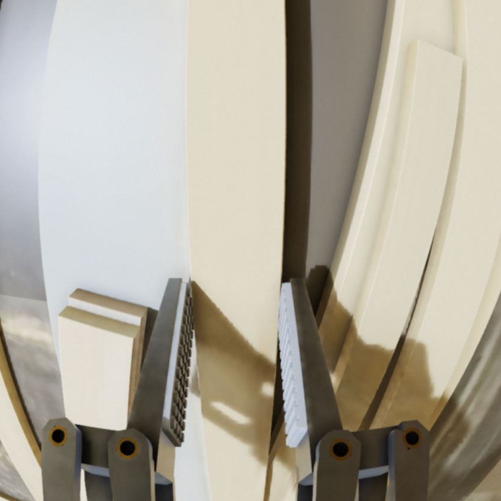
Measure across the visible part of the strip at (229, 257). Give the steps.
Real size ≈ 3.4 cm
Edges: (189, 257), (282, 257)
Size in the image = 282 − 189 = 93 px
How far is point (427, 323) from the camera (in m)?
0.127
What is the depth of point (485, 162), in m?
0.103
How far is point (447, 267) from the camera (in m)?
0.118
